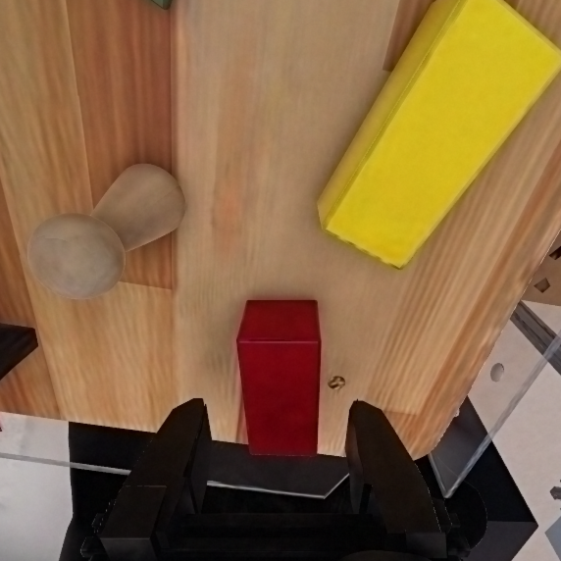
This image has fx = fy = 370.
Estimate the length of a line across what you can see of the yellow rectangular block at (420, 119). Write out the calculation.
Actual span ≈ 3.7 cm
Edges: (381, 89), (482, 169)
Span in the image = √((482 - 381)² + (169 - 89)²) = 129 px
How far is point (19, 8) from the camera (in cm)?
10.1
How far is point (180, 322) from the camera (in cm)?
15.7
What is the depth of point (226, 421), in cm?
19.1
